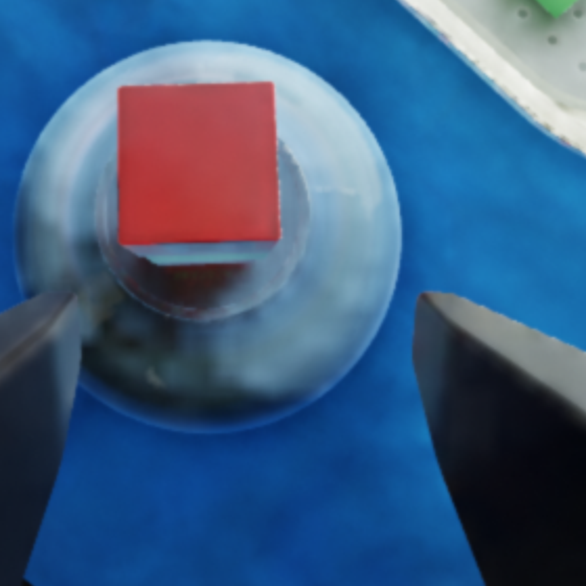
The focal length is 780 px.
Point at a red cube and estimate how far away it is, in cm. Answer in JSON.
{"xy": [210, 181], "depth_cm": 14.1}
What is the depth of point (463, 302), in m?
0.094
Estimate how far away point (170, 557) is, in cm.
28.2
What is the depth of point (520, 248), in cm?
30.1
